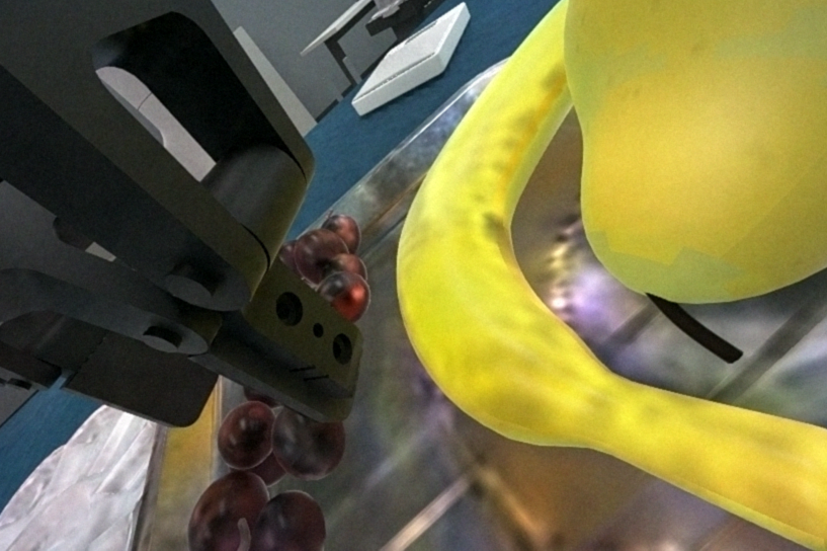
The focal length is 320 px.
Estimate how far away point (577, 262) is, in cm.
9.5
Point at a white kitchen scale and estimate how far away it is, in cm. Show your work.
Pixel: (392, 76)
Edge pixels: (352, 103), (464, 29)
Span in pixels = √((464 − 352)² + (103 − 29)²) = 134 px
True span ≈ 13.0 cm
Distance = focal length × true span / span in pixels = 320 × 13.0 / 134 = 31.0 cm
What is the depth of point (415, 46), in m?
0.329
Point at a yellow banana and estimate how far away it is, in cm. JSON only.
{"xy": [525, 381], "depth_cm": 5.9}
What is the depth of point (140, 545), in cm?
10.2
